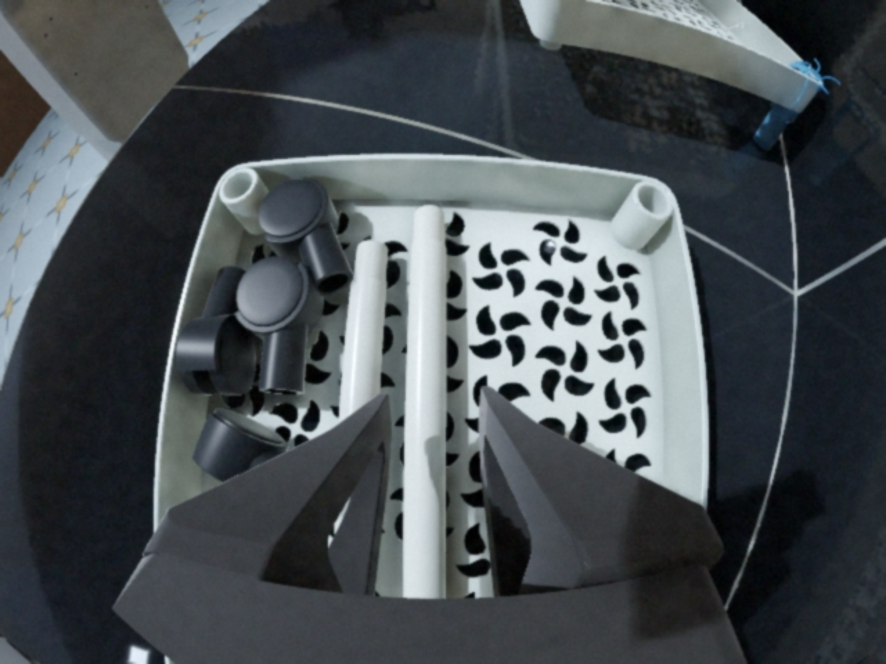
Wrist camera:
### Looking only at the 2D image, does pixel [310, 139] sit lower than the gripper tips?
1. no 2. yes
1

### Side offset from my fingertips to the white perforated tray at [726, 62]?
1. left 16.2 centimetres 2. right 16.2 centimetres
2

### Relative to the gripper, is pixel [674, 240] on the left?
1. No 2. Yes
1

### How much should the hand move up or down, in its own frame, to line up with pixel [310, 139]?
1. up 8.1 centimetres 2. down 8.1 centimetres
1

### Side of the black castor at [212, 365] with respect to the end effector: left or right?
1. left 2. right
1

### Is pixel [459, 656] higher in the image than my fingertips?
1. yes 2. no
2

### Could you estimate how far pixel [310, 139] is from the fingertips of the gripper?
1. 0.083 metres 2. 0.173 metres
2

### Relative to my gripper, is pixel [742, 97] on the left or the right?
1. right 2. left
1

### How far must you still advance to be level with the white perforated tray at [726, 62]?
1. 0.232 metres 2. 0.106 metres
2

